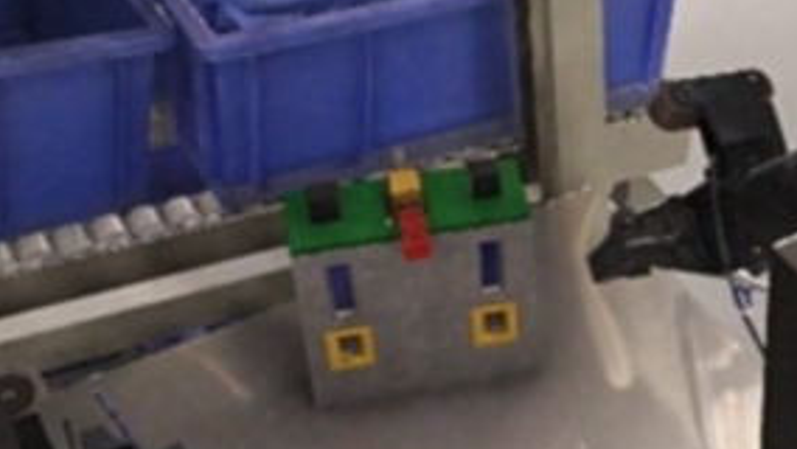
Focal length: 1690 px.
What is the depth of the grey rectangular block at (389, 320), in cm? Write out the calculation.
Real size ≈ 17.1 cm
Opposite edges: (303, 334), (535, 299)
Size in pixels = √((535 - 303)² + (334 - 299)²) = 235 px
Distance = focal length × real size / size in pixels = 1690 × 17.1 / 235 = 123.0 cm
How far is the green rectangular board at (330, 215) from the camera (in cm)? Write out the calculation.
Real size ≈ 7.2 cm
Opposite edges: (286, 222), (386, 207)
Size in pixels = √((386 - 286)² + (222 - 207)²) = 101 px
Distance = focal length × real size / size in pixels = 1690 × 7.2 / 101 = 120.5 cm
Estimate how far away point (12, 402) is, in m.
0.844
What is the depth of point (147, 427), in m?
1.270
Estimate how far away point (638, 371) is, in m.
1.313
